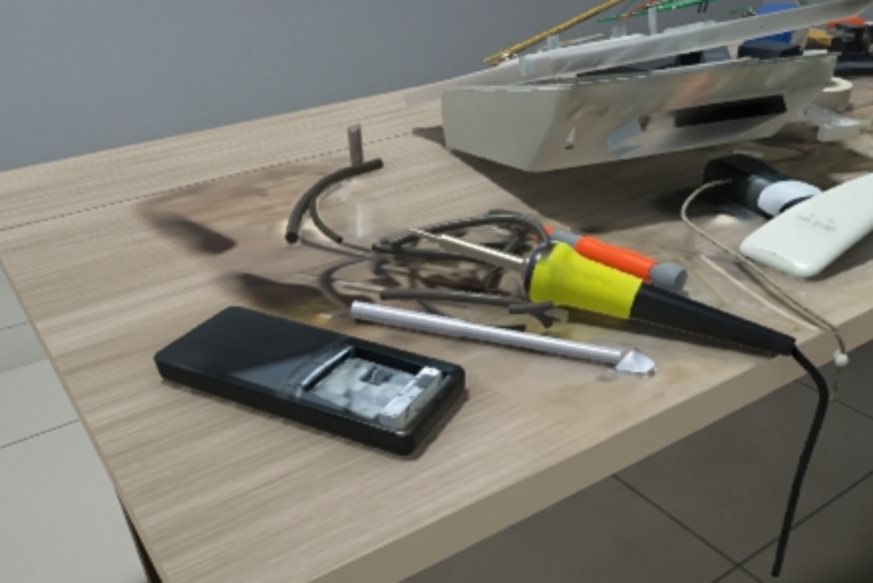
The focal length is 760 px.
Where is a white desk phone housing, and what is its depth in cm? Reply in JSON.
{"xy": [659, 100], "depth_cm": 45.8}
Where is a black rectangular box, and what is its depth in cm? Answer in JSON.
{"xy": [350, 400], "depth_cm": 32.8}
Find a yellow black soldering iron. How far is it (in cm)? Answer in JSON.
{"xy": [577, 273], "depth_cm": 38.0}
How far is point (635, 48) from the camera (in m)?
0.484
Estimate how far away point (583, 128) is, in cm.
46.1
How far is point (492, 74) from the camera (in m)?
0.532
